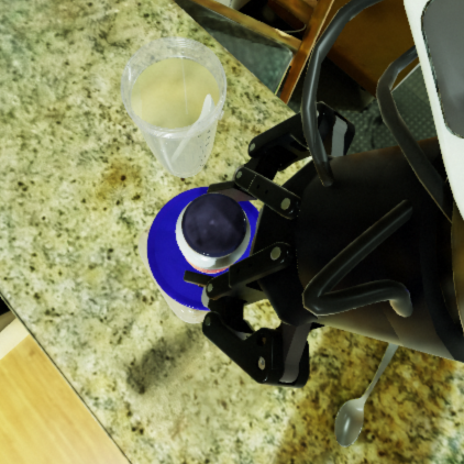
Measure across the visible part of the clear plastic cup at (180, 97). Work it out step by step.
Physical size ≈ 13.5 cm
Edges: (147, 44), (212, 148)
Size in the image = √((212 - 147)² + (148 - 44)²) = 123 px
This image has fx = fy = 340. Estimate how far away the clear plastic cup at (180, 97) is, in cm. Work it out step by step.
Distance = focal length × physical size / size in the image = 340 × 13.5 / 123 = 37.3 cm
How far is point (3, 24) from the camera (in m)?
0.57
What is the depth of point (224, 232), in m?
0.20
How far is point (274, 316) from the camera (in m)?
0.46
